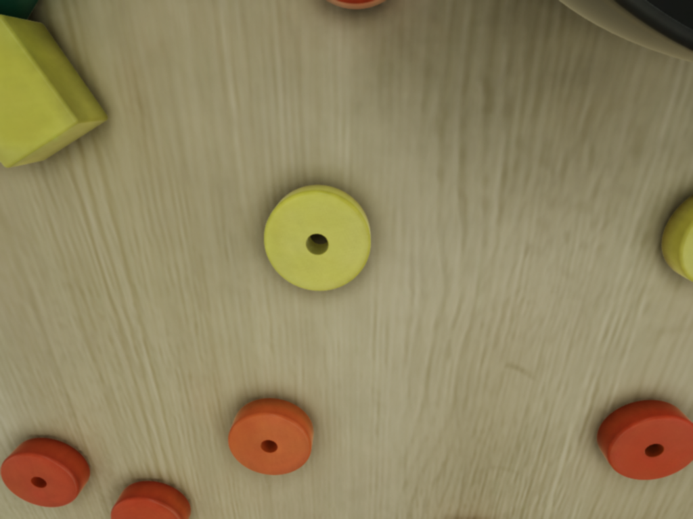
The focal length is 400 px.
Okay, how far behind pixel column 411, row 19 does the orange disc @ column 665, row 435 sit? -> 0.044 m.
quick check: pixel column 24, row 303 or the yellow disc @ column 315, row 272 closer to cam? -> The yellow disc @ column 315, row 272.
Identify the one closer to the camera: pixel column 639, row 396 or pixel column 684, row 184. -> Pixel column 684, row 184.
How far off is the orange disc @ column 665, row 435 from the yellow disc @ column 315, row 272? -> 0.158 m.
How far is pixel column 658, row 353 located from pixel column 684, row 184? -> 0.069 m.
Using depth, how far is pixel column 639, row 396 from pixel column 46, row 103? -> 0.240 m.
I'd like the distance from the camera to pixel column 417, row 298. -> 0.153 m.
